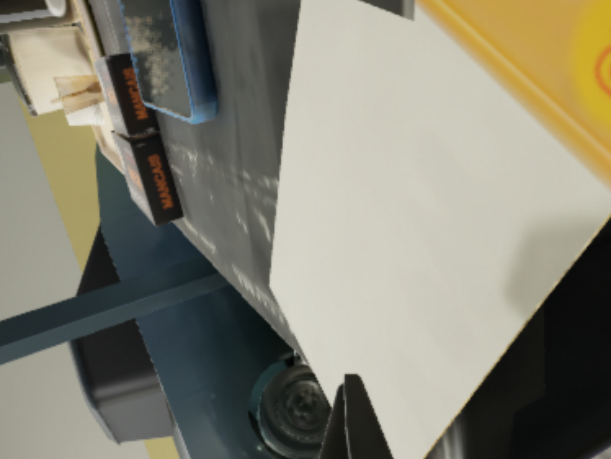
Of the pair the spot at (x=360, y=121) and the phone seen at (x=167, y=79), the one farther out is the phone seen at (x=167, y=79).
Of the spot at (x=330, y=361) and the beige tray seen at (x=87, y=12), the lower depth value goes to the spot at (x=330, y=361).
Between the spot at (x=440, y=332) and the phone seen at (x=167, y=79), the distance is 23.4 centimeters.
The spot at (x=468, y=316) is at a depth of 13.1 centimeters.
